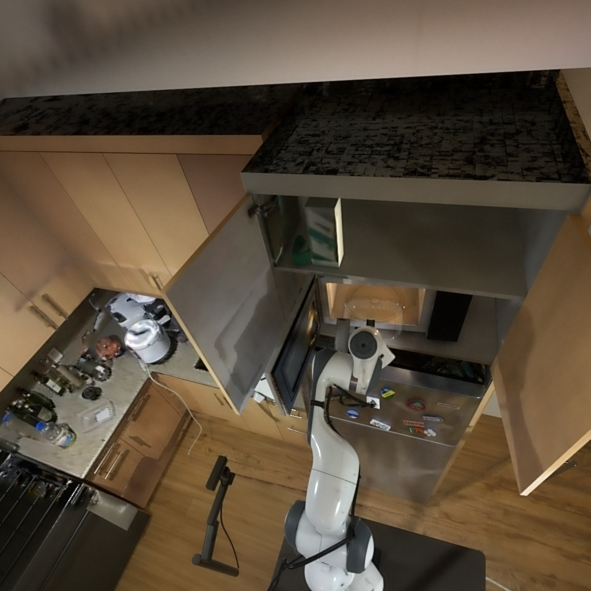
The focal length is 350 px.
| camera range to the spot at [294, 309] | 44.9 inches |
| lens-to-green container @ [300, 244] distance | 46.4 inches |
| the green container @ [300, 244] distance from the white rice cooker @ [150, 341] | 63.4 inches |
| far object the white rice cooker @ [150, 341] vs the spot at [374, 279] | The white rice cooker @ [150, 341] |
| 3D dist the spot at [284, 385] to the spot at [227, 155] | 31.4 inches |
| the spot at [395, 498] camera range | 99.2 inches |
